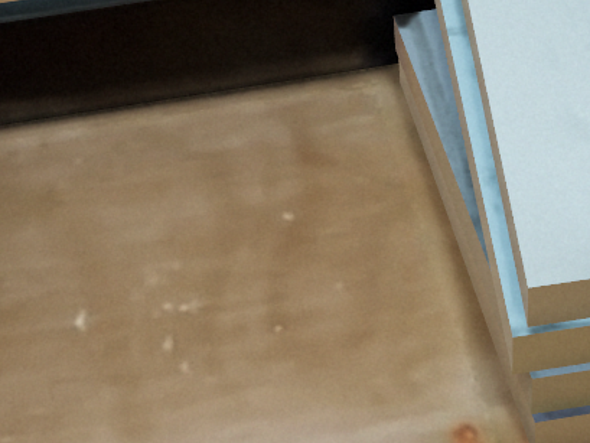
Looking through the camera, the spot at (522, 140) is about 47 cm away.
From the viewpoint of this photo, the spot at (305, 52) is 61 cm away.
The spot at (481, 124) lies at roughly 50 cm from the camera.
The extra depth of the spot at (159, 90) over the spot at (573, 51) is 11 cm.
In the real scene, the spot at (540, 325) and the spot at (522, 140) are separated by 7 cm, point to point.
The distance from the camera to the spot at (584, 110) is 48 cm.
The distance from the camera to the spot at (540, 325) is 43 cm.
